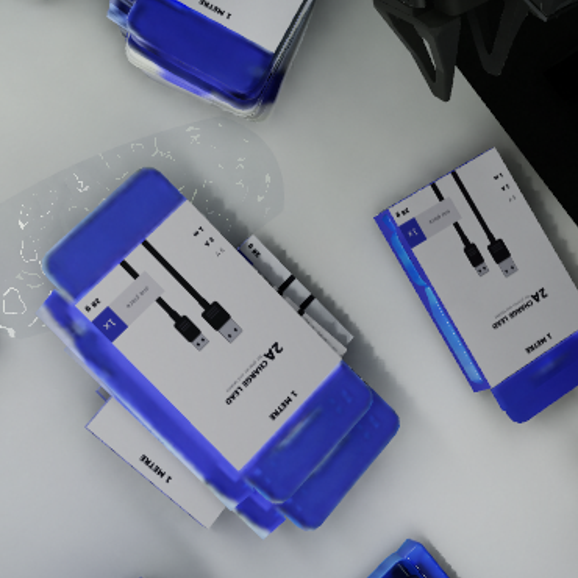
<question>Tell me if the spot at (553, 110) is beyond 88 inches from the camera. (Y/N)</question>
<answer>N</answer>
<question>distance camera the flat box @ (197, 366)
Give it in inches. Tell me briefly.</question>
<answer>Around 27.2 inches.</answer>
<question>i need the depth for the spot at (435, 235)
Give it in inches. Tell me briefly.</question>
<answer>Close to 30.3 inches.</answer>
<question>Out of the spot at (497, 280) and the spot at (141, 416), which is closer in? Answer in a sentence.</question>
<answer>It's the spot at (141, 416).</answer>
